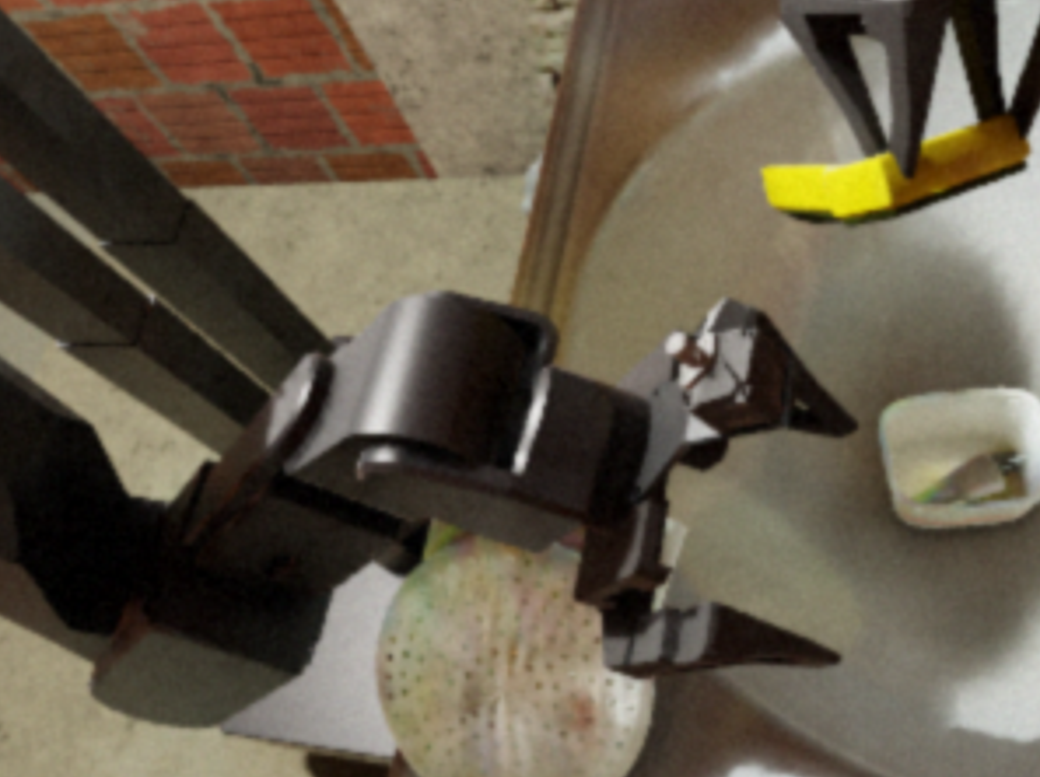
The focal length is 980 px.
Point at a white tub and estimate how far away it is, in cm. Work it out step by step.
Location: (1024, 425)
Edge pixels: (964, 392), (977, 524)
Span in pixels = √((977 − 964)² + (524 − 392)²) = 133 px
True span ≈ 9.6 cm
Depth = focal length × true span ÷ span in pixels = 980 × 9.6 ÷ 133 = 70.7 cm
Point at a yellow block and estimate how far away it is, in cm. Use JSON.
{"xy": [863, 204], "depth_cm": 37.4}
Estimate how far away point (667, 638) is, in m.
0.354
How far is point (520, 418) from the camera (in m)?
0.363
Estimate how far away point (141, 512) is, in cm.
57.7
